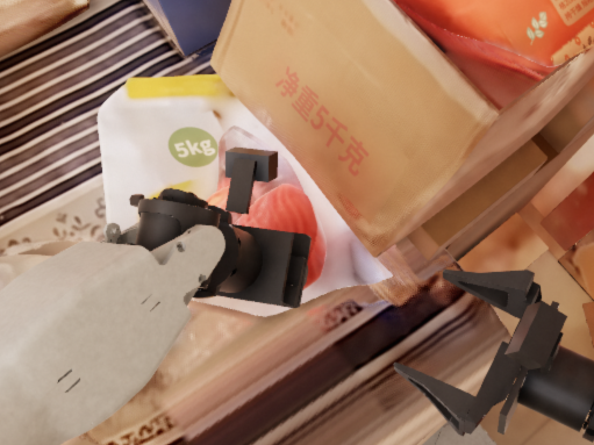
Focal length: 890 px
Q: Need depth of point (123, 208) from the camera.
A: 96.9 cm
Q: How far from point (485, 124) is point (323, 113)?
A: 19.4 cm
Q: Would you say point (172, 311) or point (323, 113) is farther from the camera?
A: point (323, 113)
Q: Distance of point (172, 311) relative to point (123, 208)?
A: 36.6 cm
